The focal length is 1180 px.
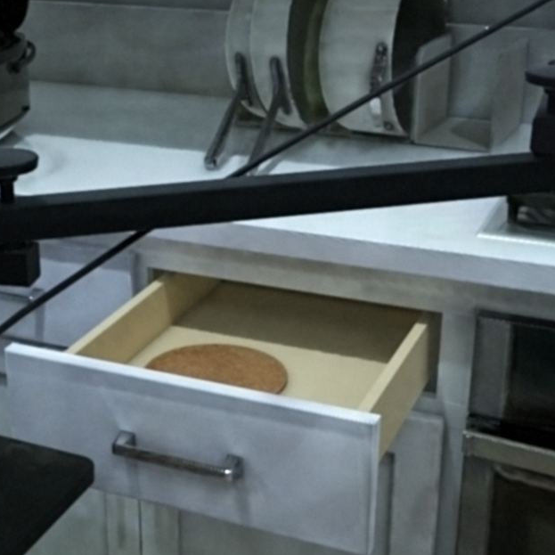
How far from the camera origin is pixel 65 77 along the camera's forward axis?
2.270 meters

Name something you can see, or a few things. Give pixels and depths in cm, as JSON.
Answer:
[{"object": "pan rack", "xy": [433, 110], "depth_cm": 193.6}]

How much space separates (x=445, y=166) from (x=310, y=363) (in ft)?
2.967

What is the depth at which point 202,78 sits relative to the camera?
2.168m

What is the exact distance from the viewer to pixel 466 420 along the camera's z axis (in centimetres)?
153.9

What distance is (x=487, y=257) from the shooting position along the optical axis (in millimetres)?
1412

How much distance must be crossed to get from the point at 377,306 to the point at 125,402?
1.805ft

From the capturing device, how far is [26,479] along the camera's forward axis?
1206mm

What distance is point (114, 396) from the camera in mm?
1292

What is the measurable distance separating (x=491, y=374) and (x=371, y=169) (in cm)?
86.5

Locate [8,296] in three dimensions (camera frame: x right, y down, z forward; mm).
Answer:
(-388, 27, 1676)

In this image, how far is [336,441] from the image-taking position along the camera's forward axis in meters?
1.208

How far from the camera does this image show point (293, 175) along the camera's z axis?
64.5 centimetres

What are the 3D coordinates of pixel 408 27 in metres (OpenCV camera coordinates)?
(0.215, -0.414, 1.982)
